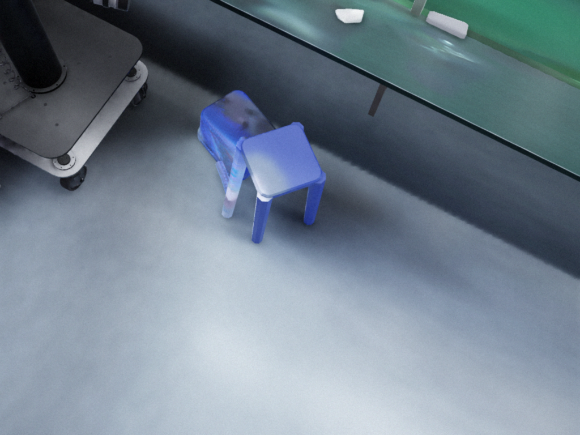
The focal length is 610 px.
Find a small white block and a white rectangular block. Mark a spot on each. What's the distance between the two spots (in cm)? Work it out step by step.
Small white block: at (344, 17), depth ≈ 218.1 cm
White rectangular block: at (452, 24), depth ≈ 219.4 cm
Difference across the image ≈ 39.0 cm
Depth difference = 219.4 - 218.1 = 1.3 cm
Total distance = sqrt(difference across the image^2 + depth difference^2) = sqrt(39.0^2 + 1.3^2) = 39.0 cm
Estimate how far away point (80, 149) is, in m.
2.500
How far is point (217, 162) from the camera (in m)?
2.701
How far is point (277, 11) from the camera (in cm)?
218.2
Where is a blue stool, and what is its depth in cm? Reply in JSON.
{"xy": [279, 161], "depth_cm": 229.5}
